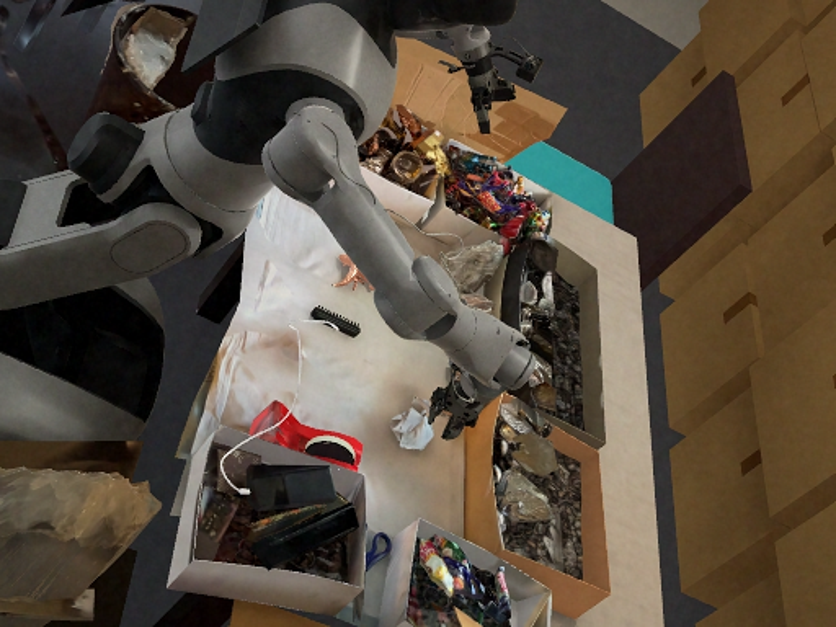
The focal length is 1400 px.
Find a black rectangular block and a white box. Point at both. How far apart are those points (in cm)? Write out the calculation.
Black rectangular block: pixel (268, 482), depth ≈ 228.5 cm
White box: pixel (240, 586), depth ≈ 221.4 cm
Difference across the image ≈ 16.1 cm
Depth difference = 228.5 − 221.4 = 7.1 cm
Total distance = √(difference across the image² + depth difference²) = √(16.1² + 7.1²) = 17.6 cm
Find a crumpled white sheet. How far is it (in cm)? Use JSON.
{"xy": [417, 413], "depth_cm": 267.2}
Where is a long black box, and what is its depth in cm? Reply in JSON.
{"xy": [273, 551], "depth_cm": 219.6}
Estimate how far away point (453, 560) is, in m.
2.42
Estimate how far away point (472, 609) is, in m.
2.43
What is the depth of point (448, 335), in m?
2.25
